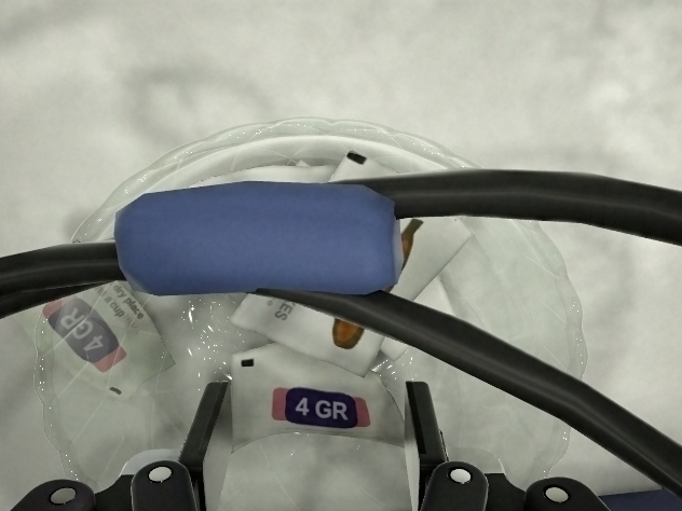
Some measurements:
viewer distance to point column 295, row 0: 17.1 cm
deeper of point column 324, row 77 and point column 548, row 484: point column 324, row 77
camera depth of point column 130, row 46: 17.3 cm
